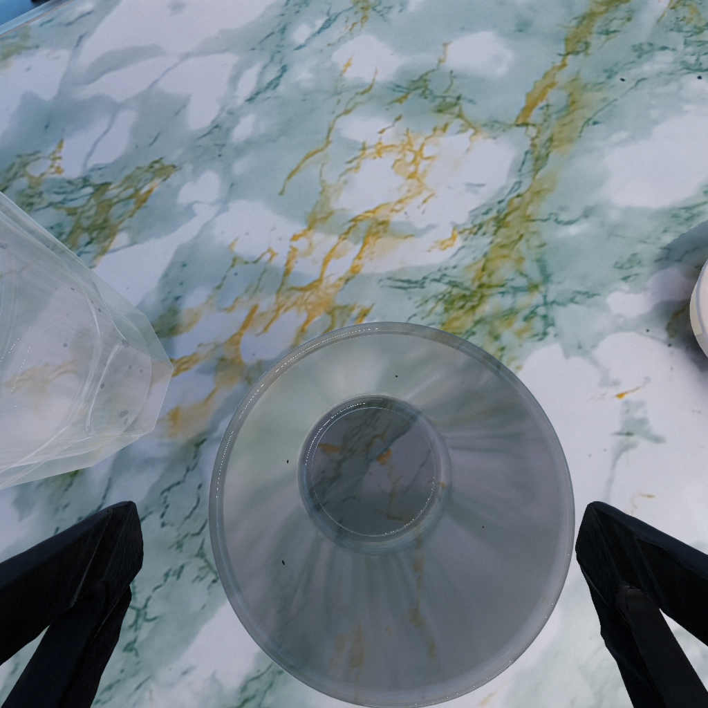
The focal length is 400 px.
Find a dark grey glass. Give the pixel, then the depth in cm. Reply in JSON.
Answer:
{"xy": [451, 514], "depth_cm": 13.7}

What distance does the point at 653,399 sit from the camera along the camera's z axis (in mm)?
163

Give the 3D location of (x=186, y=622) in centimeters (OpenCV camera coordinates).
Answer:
(-6.1, 9.8, 14.7)

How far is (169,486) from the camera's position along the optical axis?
0.156 m

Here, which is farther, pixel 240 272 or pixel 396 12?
pixel 396 12

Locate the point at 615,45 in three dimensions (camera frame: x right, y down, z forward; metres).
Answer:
(0.130, -0.153, 0.200)

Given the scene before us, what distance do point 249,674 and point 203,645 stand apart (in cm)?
1.9

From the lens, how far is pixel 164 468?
0.518 feet

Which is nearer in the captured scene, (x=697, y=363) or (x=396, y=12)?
(x=697, y=363)

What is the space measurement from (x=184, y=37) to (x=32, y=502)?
0.223m

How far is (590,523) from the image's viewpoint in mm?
79

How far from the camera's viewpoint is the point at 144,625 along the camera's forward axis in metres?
0.146

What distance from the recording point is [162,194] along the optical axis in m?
0.183

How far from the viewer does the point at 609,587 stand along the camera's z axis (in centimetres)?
7.1

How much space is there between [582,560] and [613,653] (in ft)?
0.049

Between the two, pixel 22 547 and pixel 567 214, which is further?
pixel 567 214

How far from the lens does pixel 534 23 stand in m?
0.203

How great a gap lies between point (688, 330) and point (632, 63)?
0.443 feet
